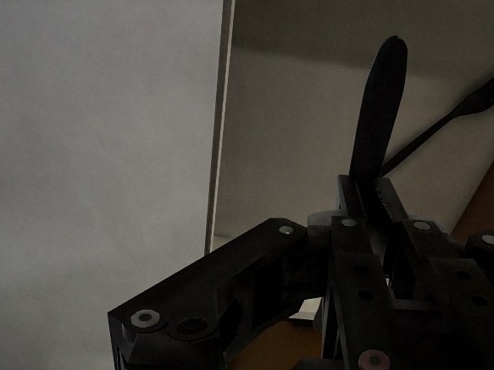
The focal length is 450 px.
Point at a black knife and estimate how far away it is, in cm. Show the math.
Pixel: (366, 150)
Opposite edges: (358, 115), (393, 125)
Span in the image = √((393 − 358)² + (125 − 115)²) = 36 px
Actual span ≈ 1.3 cm
Distance from the camera = focal length × actual span ÷ span in the image = 450 × 1.3 ÷ 36 = 16.2 cm
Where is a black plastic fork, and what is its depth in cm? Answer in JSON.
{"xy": [467, 107], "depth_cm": 37.1}
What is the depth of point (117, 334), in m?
0.090
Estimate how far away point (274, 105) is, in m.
0.373
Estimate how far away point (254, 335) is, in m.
0.121
